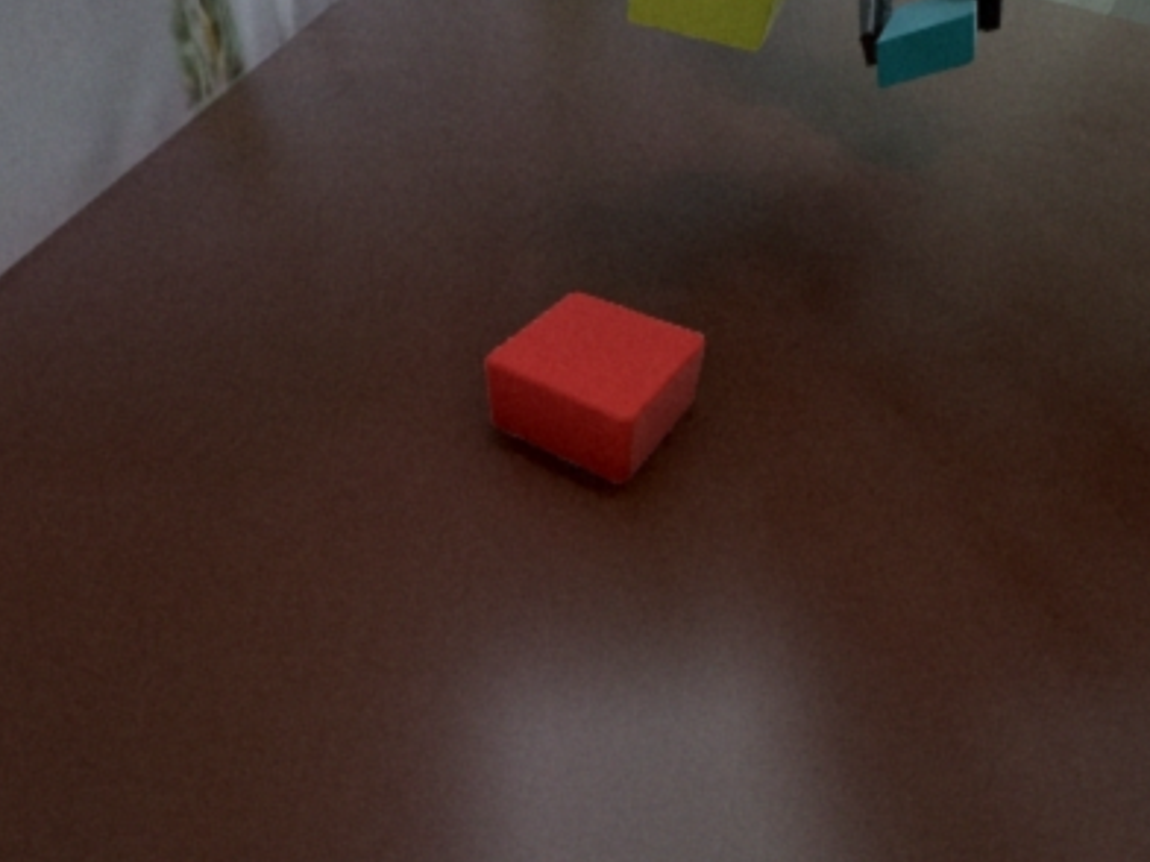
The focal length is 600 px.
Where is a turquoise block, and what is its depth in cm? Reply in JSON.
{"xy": [951, 16], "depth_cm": 19.5}
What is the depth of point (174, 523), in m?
0.10
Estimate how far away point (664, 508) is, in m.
0.10
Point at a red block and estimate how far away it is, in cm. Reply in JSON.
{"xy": [591, 406], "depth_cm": 9.5}
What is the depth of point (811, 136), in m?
0.24
